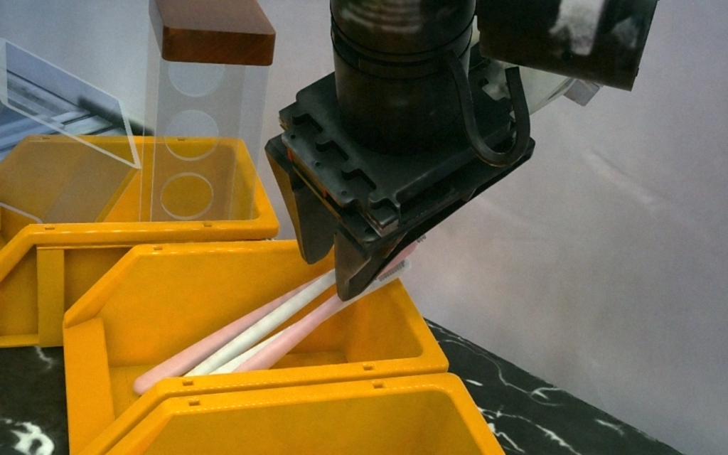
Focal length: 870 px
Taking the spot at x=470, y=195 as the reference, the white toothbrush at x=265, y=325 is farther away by 7 cm.
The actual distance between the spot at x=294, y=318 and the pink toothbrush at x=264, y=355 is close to 8 cm.
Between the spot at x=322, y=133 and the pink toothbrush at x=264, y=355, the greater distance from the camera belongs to the pink toothbrush at x=264, y=355.
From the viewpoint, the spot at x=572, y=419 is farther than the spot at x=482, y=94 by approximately 14 cm.
